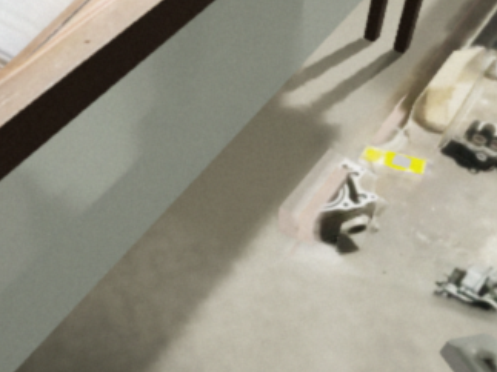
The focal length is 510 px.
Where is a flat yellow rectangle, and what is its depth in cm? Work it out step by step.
Pixel: (377, 163)
Edges: (361, 155), (424, 172)
Size in the image = √((424 − 361)² + (172 − 155)²) = 65 px
Real size ≈ 12.6 cm
Depth = focal length × real size / size in the image = 510 × 12.6 / 65 = 98.9 cm
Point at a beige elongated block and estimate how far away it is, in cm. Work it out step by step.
Pixel: (440, 91)
Edges: (429, 83), (462, 104)
Size in the image = √((462 − 429)² + (104 − 83)²) = 39 px
Real size ≈ 8.5 cm
Depth = focal length × real size / size in the image = 510 × 8.5 / 39 = 111.2 cm
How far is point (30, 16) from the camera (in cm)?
31.8
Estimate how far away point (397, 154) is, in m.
1.027
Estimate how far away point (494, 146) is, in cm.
100.6
